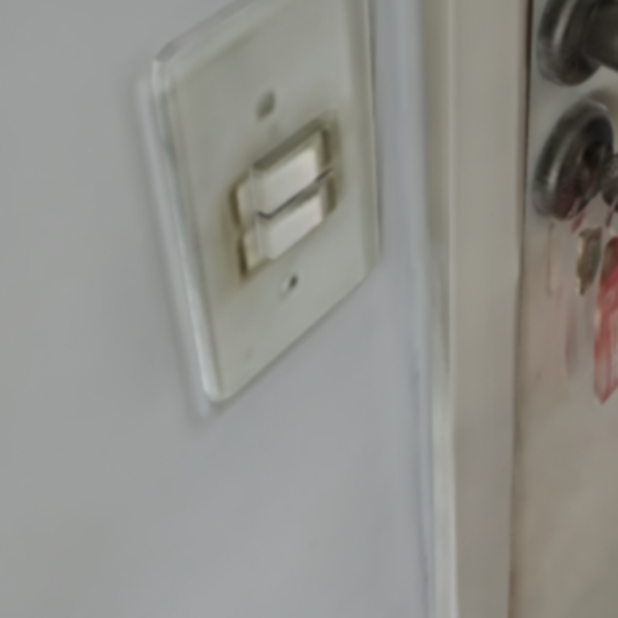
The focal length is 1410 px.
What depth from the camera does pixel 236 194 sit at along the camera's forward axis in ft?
1.229

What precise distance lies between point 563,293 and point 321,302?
0.677 feet

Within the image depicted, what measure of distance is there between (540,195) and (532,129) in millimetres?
31

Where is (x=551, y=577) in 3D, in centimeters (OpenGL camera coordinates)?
(13.0, -14.4, -75.2)

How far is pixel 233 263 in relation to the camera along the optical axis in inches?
15.21

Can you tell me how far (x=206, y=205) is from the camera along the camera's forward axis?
366 mm

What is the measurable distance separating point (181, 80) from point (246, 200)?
4.9 centimetres

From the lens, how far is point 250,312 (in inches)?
15.85

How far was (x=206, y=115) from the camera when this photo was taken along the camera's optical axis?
1.154 feet

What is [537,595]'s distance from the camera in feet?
2.442

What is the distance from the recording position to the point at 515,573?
0.702 m

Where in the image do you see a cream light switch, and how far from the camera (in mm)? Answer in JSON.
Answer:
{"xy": [285, 62], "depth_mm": 369}

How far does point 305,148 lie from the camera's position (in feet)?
1.256

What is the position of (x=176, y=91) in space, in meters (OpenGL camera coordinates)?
(-0.031, 0.052, -0.339)
